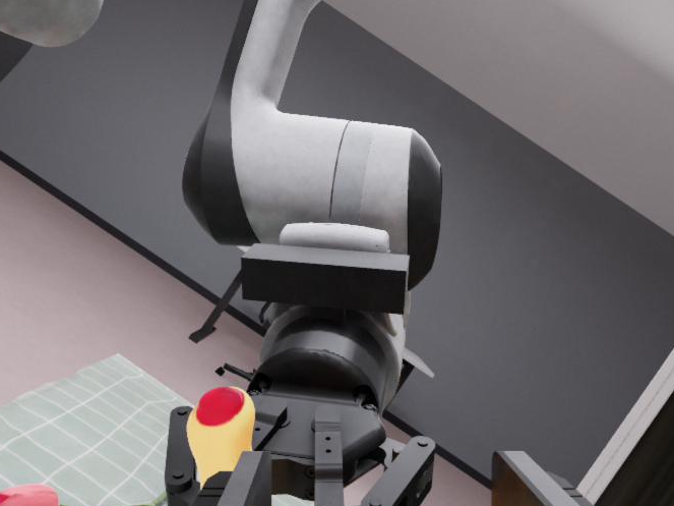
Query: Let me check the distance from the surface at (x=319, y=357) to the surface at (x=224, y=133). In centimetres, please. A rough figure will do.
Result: Close to 17 centimetres.
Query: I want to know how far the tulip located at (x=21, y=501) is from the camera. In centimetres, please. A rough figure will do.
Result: It's 43 centimetres away.
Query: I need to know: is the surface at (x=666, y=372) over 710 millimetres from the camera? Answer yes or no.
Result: yes
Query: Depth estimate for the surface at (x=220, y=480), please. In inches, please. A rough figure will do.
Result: The camera is 5 inches from the surface at (x=220, y=480).
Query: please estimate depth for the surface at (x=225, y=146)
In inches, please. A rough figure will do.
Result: Its depth is about 16 inches.
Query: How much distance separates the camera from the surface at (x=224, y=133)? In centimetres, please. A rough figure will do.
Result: About 40 centimetres from the camera.
